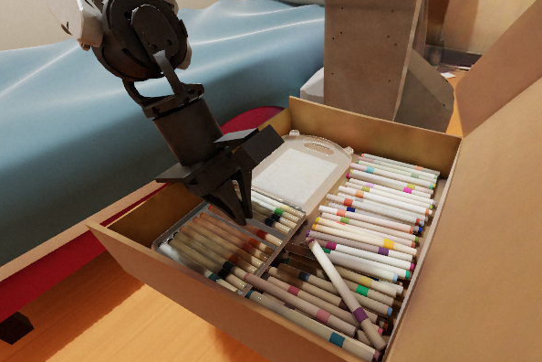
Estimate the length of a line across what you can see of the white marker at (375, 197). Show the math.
Real size ≈ 12.6 cm
Endpoints: (338, 188), (428, 212)
Apparent size = √((428 − 338)² + (212 − 188)²) = 93 px
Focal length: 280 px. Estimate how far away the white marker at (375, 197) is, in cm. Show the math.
Distance = focal length × real size ÷ apparent size = 280 × 12.6 ÷ 93 = 37.9 cm
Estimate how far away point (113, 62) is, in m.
0.26
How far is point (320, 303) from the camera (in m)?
0.28
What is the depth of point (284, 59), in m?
1.00
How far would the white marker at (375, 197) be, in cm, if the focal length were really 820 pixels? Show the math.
Distance = focal length × real size ÷ apparent size = 820 × 12.6 ÷ 93 = 111.1 cm
